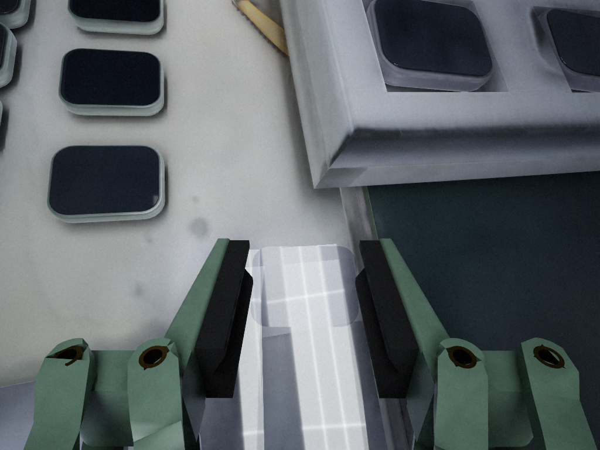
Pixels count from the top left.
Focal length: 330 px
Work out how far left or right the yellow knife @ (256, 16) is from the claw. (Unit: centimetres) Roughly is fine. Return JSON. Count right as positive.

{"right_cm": -3}

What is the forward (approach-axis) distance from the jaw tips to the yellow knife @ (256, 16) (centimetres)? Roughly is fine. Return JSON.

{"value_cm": 14}

